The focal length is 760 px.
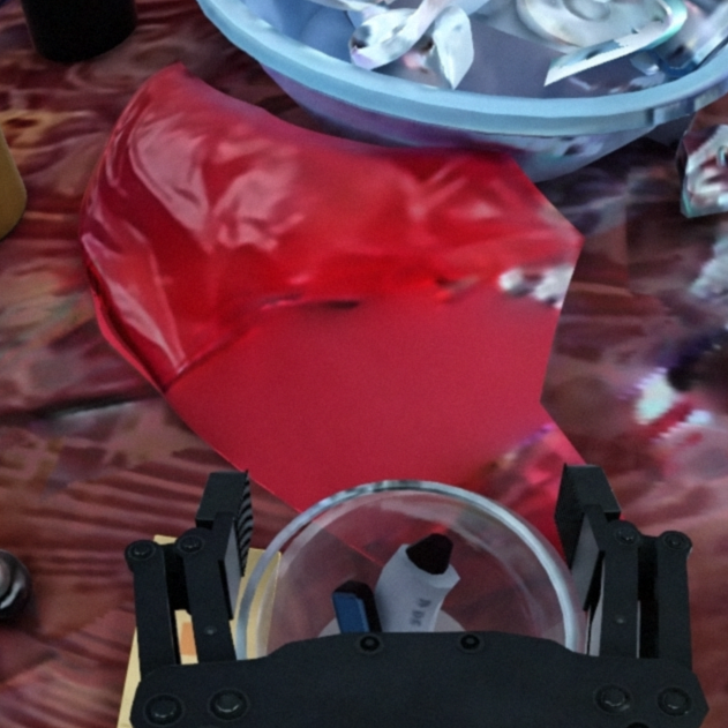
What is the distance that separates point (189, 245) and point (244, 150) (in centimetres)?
5.1

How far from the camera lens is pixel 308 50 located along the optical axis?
1.065ft

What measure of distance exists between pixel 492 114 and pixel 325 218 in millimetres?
87

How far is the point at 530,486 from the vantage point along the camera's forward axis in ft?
1.048

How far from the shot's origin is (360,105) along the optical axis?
1.039 ft

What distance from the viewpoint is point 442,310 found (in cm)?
33.5

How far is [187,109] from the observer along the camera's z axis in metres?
0.368

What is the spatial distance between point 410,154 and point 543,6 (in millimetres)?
115

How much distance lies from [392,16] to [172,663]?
12.95 inches

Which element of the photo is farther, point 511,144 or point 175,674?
point 511,144

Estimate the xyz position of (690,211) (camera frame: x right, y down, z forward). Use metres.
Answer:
(0.180, -0.081, 0.386)

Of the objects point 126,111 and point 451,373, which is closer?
point 451,373

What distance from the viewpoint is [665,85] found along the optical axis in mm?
322

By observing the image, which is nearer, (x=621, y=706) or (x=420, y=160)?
(x=621, y=706)

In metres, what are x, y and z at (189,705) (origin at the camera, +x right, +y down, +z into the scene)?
(-0.027, 0.053, 0.108)

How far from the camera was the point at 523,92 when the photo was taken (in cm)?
40.5

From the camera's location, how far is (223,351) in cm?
33.5
